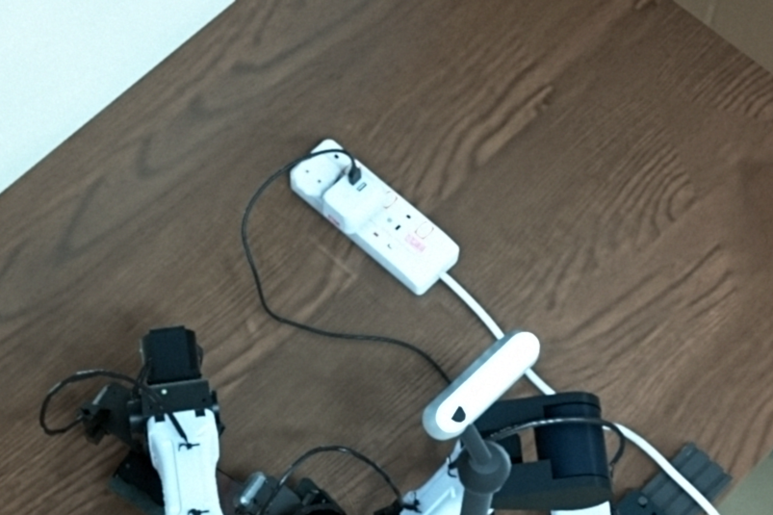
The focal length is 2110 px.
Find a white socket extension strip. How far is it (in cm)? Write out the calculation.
Position in the image: (371, 222)
Edge pixels: (352, 240), (394, 191)
Span in the image = √((394 − 352)² + (240 − 191)²) = 65 px
Real span ≈ 7.3 cm
Distance = focal length × real span ÷ span in the image = 2110 × 7.3 ÷ 65 = 237.0 cm
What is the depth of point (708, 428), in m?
2.332
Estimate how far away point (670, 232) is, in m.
2.431
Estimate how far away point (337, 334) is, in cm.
236.4
